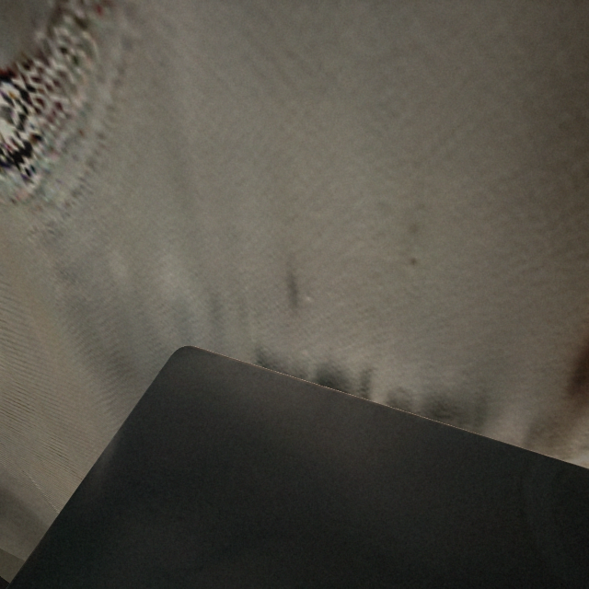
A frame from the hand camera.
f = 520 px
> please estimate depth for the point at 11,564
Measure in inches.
30.3 inches, roughly.
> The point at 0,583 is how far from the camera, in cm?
Somewhere near 63.2 centimeters.
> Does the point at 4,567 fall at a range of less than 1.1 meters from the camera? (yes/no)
Yes
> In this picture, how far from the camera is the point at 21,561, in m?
Close to 0.773 meters.
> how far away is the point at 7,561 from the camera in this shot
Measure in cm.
Close to 77.3 centimeters.
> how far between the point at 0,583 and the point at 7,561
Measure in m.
Around 0.163 meters.
